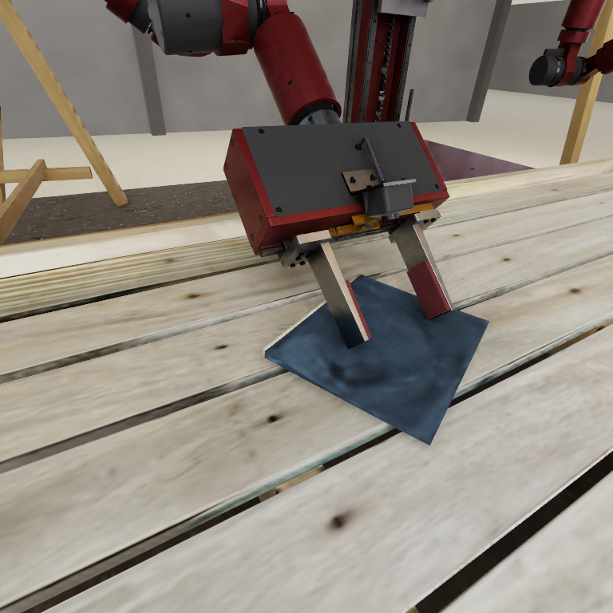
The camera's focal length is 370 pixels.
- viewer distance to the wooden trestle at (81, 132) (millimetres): 1352
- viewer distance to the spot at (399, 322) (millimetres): 288
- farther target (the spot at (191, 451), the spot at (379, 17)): spot at (379, 17)
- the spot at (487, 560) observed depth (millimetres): 495
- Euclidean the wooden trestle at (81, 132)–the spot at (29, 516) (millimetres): 1564
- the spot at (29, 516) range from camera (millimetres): 161
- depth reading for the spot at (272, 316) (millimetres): 292
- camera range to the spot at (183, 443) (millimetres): 194
